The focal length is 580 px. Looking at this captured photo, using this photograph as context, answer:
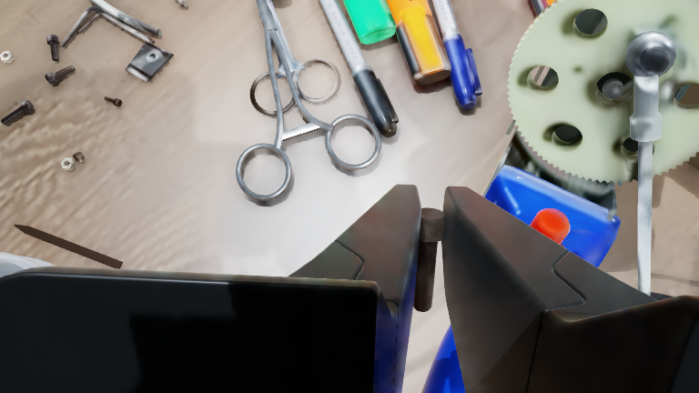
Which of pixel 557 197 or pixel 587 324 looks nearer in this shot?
pixel 587 324

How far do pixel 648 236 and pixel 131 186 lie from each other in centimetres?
27.0

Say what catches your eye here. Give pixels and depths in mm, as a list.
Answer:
- silver marker (379, 110): 326 mm
- steel locking forceps (275, 147): 329 mm
- green highlighter (377, 21): 341 mm
- thin dark brown strip (65, 243): 327 mm
- steel pliers (106, 8): 365 mm
- orange highlighter (420, 32): 335 mm

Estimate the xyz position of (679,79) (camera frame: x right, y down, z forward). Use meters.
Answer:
(0.119, -0.042, 0.208)

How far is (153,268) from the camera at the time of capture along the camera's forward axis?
12.62 inches

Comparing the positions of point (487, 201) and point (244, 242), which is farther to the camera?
point (244, 242)

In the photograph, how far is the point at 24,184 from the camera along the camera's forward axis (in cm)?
34.1

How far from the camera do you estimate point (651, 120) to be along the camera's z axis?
0.21m

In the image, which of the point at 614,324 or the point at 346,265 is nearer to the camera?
the point at 614,324

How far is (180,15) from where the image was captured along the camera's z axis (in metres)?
0.37

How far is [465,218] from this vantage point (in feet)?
0.29

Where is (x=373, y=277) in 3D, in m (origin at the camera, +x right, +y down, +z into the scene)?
(0.003, 0.009, 0.067)

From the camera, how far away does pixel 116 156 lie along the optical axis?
343 mm

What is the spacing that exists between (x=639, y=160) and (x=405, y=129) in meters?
0.14

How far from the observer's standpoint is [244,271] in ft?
1.04

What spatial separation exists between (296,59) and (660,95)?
207 millimetres

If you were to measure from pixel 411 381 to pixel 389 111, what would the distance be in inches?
5.76

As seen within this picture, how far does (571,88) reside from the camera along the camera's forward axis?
0.736 feet
